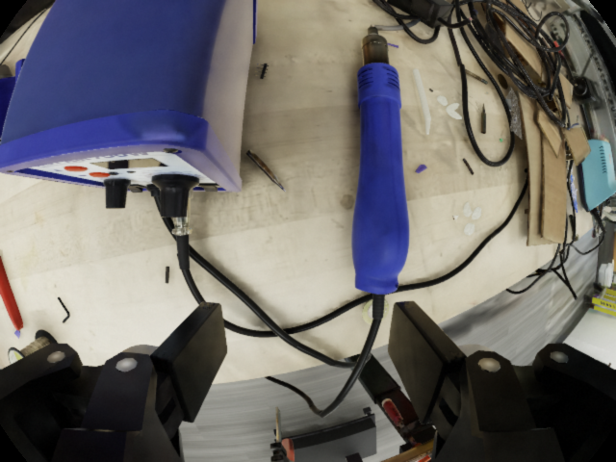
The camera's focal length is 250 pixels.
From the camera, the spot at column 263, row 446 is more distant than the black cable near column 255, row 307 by 39.7 in.
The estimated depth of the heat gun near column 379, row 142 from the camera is 6.6 in.
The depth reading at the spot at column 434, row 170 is 8.7 in.
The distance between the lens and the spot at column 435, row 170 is 8.7 in.
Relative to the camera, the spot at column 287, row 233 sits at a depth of 7.8 in.
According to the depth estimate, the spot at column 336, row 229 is 8.1 in from the camera.
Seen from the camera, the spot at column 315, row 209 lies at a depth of 7.9 in.
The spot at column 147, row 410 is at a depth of 1.1 in.
